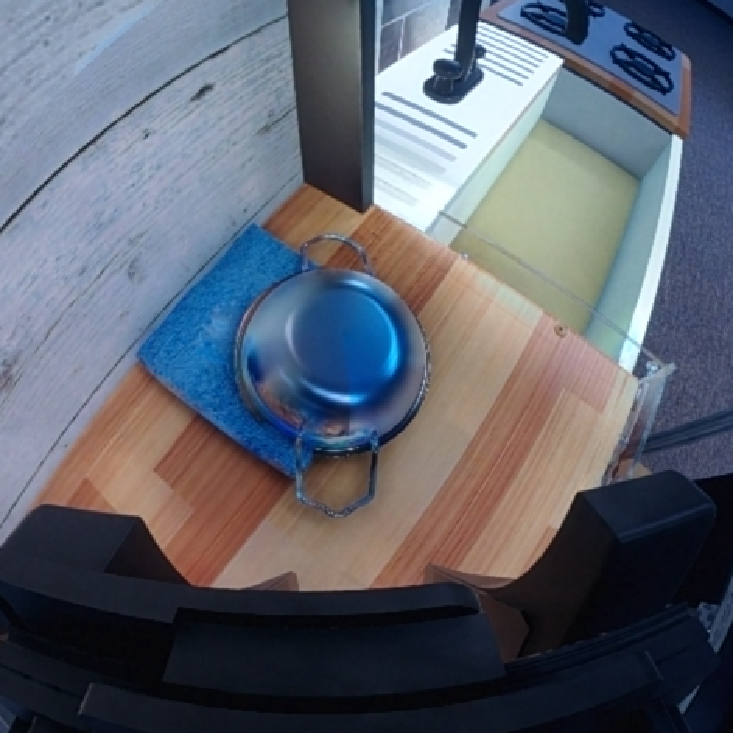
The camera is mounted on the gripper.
Q: how far are the fingertips from the silver metal cookware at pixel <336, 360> in cm?
Answer:
Something like 8.8cm.
Tell me which way, left or right, the TCP should go for the blue folded cloth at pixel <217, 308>.
Answer:
Looks like left.
What left-right shift would put the TCP in line with pixel <459, 455> in cm?
Answer:
That's 5.1cm to the right.
Distance the end effector must still advance to draw even with the blue folded cloth in cm?
Answer:
Something like 10.1cm.
From the tips of the fingers, how far forward along the approach axis is pixel <459, 455> in cm?
Answer:
6.0cm along the approach axis.
need the TCP aimed at the blue folded cloth, camera frame up or down?
Answer:
Up, in the image.
